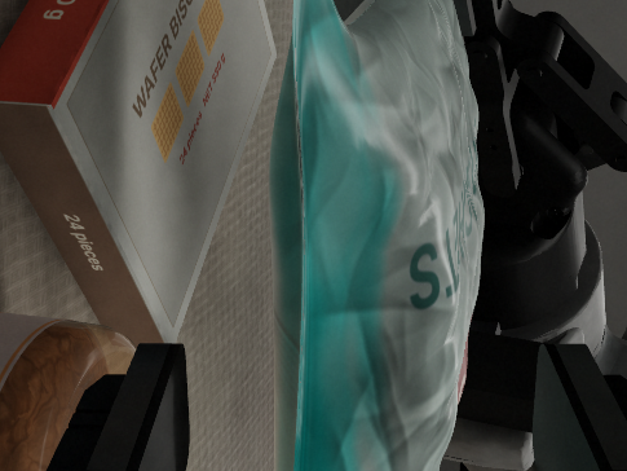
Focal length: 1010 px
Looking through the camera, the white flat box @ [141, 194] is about forty-two centimetres away.
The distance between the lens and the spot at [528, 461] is thirty-nine centimetres.
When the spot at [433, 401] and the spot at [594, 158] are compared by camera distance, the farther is the spot at [594, 158].
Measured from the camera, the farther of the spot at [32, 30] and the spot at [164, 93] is the spot at [164, 93].
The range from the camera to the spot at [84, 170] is thirty-seven centimetres.
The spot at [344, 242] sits fifteen centimetres from the camera.
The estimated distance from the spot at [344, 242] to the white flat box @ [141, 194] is twenty-eight centimetres.
